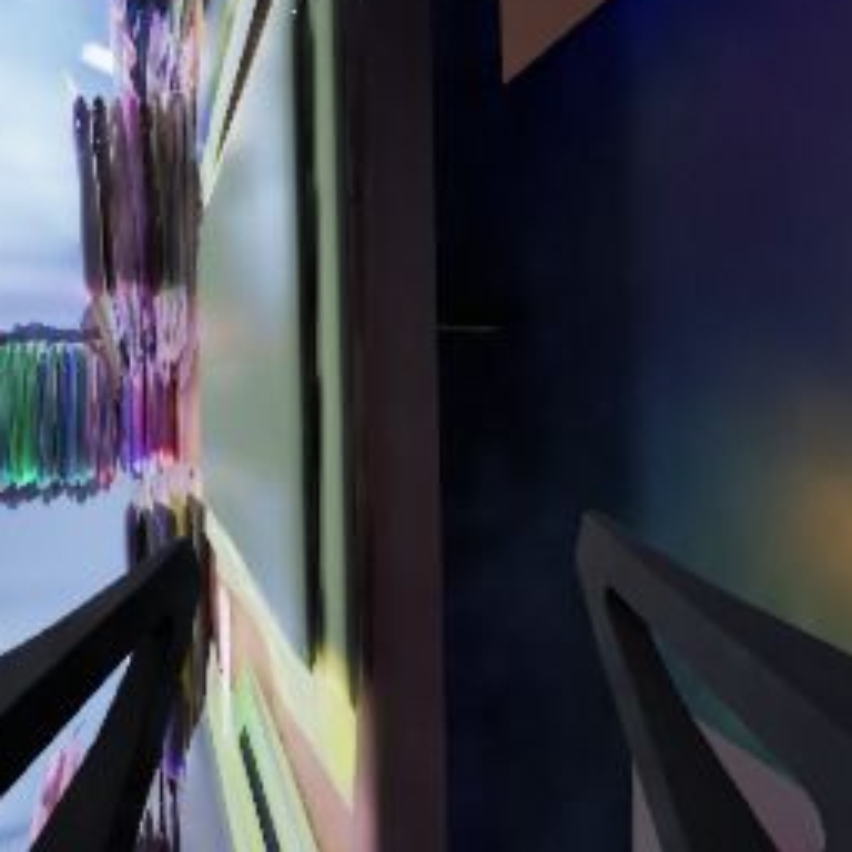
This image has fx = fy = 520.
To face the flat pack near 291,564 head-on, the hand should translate 0.034 meters to the left and 0.056 meters down.
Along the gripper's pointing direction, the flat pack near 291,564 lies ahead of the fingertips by 0.048 meters.
